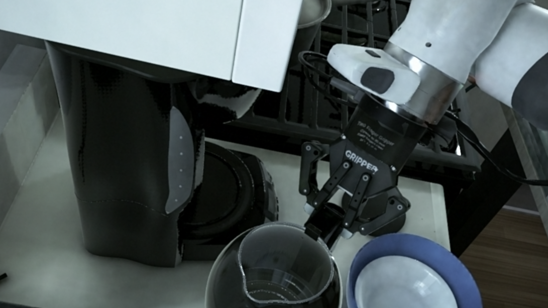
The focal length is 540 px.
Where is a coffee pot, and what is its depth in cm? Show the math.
Pixel: (296, 306)
Edges: (207, 284), (342, 290)
Apparent span = √((342 − 207)² + (290 − 284)²) = 135 px
Actual span ≈ 14.1 cm
Depth = focal length × actual span ÷ apparent span = 540 × 14.1 ÷ 135 = 56.4 cm
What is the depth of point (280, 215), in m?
0.765
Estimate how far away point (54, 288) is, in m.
0.635
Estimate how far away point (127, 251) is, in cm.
66.0
